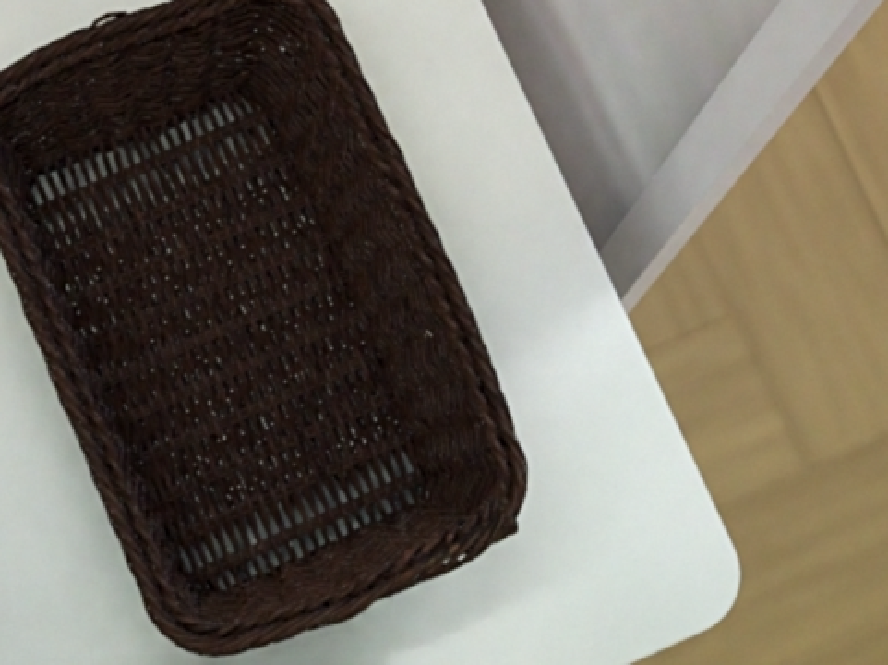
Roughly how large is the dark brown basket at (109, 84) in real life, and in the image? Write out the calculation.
Real size ≈ 30.7 cm
Opposite edges: (123, 11), (369, 606)
Apparent size = √((369 - 123)² + (606 - 11)²) = 644 px
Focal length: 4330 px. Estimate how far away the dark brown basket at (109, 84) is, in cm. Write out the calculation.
Distance = focal length × real size / apparent size = 4330 × 30.7 / 644 = 206.4 cm
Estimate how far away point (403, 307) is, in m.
2.09
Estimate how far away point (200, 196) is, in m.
2.14
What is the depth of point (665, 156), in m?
2.11
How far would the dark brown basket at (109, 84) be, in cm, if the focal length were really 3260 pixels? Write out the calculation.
Distance = focal length × real size / apparent size = 3260 × 30.7 / 644 = 155.4 cm
